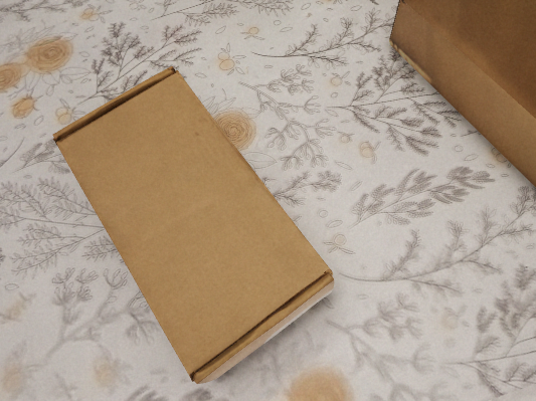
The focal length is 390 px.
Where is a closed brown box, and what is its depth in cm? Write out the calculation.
Position in the image: (245, 265)
Edge pixels: (124, 262), (263, 181)
Span in pixels = √((263 - 124)² + (262 - 181)²) = 161 px
Actual span ≈ 9.2 cm
Depth = focal length · actual span / span in pixels = 390 · 9.2 / 161 = 22.3 cm
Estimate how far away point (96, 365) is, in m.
0.252
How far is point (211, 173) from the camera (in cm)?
24.3
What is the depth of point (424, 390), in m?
0.242
